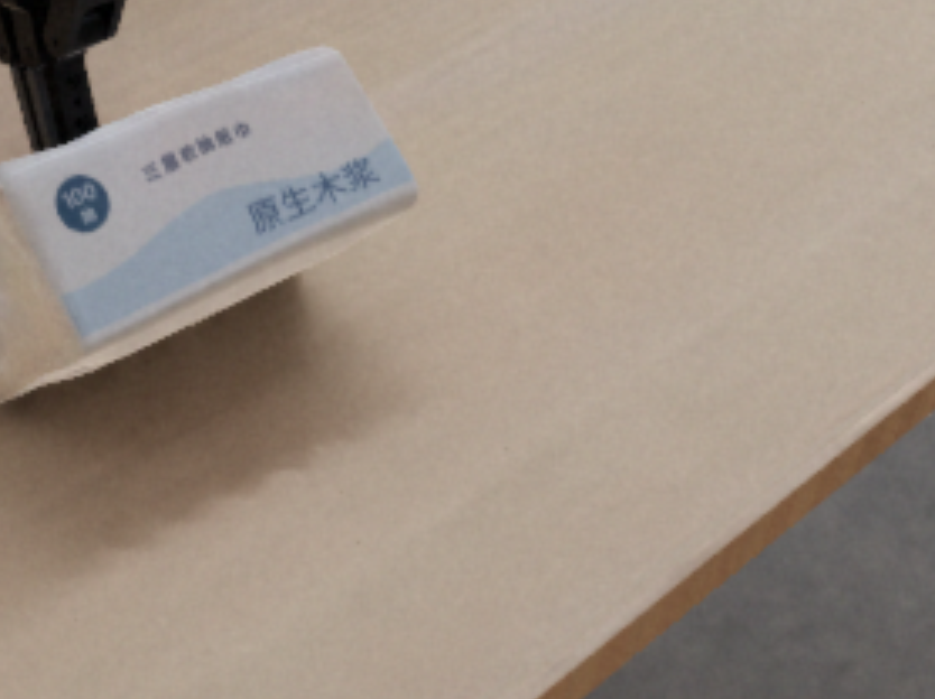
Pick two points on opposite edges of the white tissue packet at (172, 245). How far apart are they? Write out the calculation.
Physical size: about 7.6 cm
Edge pixels: (115, 121), (205, 318)
Apparent size = sqrt((205 - 115)^2 + (318 - 121)^2) = 217 px
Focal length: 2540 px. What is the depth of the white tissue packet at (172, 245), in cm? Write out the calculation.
Distance = focal length * physical size / apparent size = 2540 * 7.6 / 217 = 89.0 cm
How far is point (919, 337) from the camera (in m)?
1.036
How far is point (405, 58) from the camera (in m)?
1.114
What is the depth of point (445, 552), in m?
0.906
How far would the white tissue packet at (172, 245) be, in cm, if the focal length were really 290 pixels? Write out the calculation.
Distance = focal length * physical size / apparent size = 290 * 7.6 / 217 = 10.2 cm
